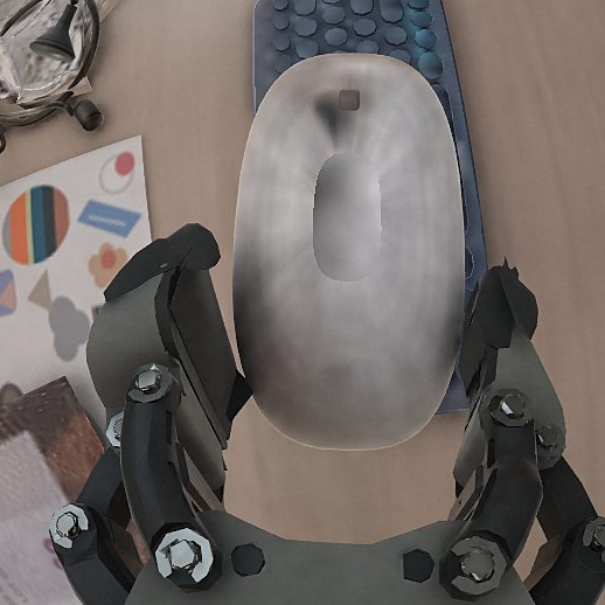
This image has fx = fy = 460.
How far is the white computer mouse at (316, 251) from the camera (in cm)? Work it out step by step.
Real size: about 6.1 cm
Edges: (233, 251), (464, 251)
Size in pixels = 464 - 233 = 231 px
Distance = focal length * real size / size in pixels = 460 * 6.1 / 231 = 12.1 cm
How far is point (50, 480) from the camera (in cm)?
23.8
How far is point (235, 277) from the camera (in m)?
0.121
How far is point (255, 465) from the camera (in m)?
0.259
